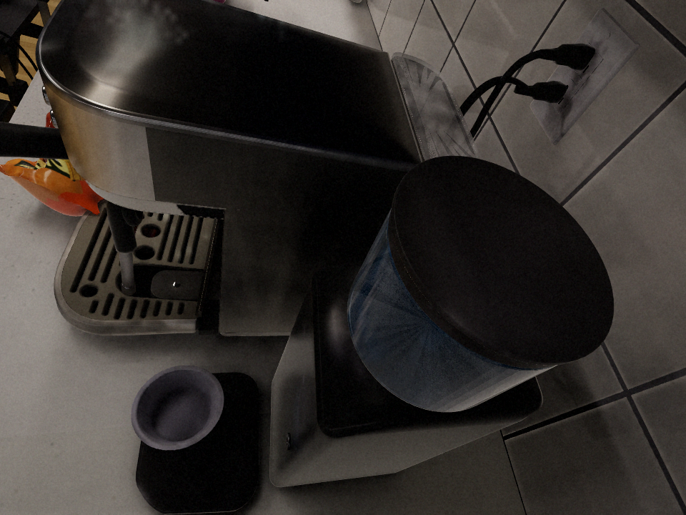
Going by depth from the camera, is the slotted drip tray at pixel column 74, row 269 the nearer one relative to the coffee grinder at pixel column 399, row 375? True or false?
False.

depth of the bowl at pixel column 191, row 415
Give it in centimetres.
40.9

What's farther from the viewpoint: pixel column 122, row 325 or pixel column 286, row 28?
pixel column 122, row 325

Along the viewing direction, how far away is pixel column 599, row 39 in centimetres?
37.2

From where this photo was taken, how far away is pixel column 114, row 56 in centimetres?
24.7

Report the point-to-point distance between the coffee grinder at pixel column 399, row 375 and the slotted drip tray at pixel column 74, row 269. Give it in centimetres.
38.9

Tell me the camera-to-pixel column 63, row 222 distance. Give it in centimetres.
51.4

